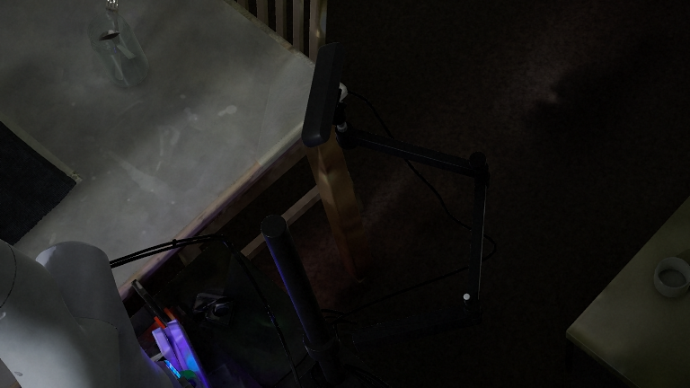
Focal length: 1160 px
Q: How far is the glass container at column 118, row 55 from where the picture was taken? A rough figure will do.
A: About 2.0 metres
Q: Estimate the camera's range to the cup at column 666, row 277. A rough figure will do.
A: About 2.1 metres
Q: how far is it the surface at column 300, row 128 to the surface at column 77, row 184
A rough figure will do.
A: About 0.4 metres
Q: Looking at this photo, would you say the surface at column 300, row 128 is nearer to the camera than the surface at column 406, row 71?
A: Yes
